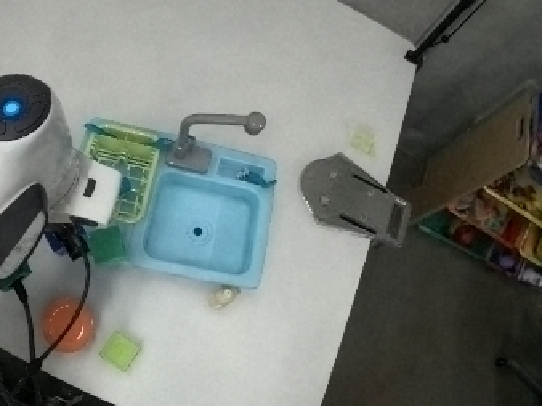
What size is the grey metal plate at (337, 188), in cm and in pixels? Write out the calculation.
True span ≈ 28.9 cm
Opposite edges: (301, 170), (401, 245)
Span in the image = √((401 − 301)² + (245 − 170)²) = 125 px
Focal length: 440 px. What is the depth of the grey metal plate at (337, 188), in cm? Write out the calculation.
Distance from the camera = focal length × true span / span in the image = 440 × 28.9 / 125 = 101.7 cm
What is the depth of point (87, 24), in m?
0.928
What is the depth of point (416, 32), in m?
1.254
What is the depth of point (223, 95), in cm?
100.1
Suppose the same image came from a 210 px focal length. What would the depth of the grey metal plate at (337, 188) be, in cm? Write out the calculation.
Distance from the camera = focal length × true span / span in the image = 210 × 28.9 / 125 = 48.6 cm
